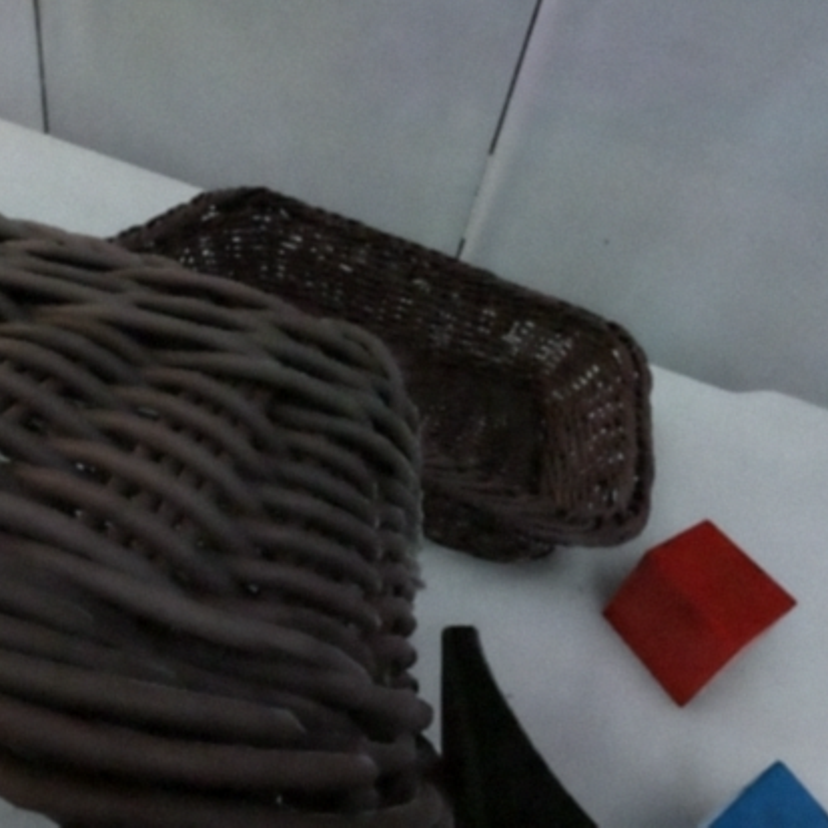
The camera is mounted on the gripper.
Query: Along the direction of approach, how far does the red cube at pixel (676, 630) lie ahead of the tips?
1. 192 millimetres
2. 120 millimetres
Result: 2
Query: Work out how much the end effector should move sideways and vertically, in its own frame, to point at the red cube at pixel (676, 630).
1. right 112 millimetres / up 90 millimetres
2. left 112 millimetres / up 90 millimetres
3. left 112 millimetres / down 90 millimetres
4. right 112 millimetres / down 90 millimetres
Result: 4
